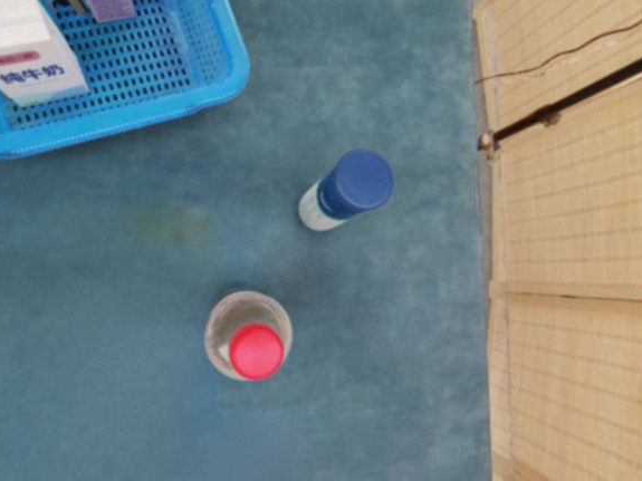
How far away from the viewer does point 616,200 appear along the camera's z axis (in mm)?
962

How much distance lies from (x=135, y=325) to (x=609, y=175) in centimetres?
107.0

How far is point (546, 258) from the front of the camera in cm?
117.8

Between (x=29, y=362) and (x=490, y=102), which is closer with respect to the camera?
(x=29, y=362)

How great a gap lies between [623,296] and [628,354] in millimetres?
131

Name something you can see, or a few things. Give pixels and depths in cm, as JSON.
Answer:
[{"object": "white carton", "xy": [22, 70], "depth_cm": 38.3}]

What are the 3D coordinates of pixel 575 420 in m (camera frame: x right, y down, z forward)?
(0.628, 0.444, 1.002)

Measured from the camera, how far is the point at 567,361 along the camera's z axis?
1059mm

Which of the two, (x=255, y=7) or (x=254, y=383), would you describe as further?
(x=255, y=7)

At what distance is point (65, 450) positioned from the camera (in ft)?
1.42

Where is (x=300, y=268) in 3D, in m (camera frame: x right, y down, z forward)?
(-0.023, 0.032, 0.496)

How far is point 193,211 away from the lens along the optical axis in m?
0.47

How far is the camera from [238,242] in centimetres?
48.3

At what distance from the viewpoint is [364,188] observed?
338mm

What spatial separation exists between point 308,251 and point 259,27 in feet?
0.89

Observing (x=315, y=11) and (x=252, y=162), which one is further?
(x=315, y=11)

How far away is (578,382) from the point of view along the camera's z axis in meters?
1.01

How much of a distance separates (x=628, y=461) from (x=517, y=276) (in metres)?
0.57
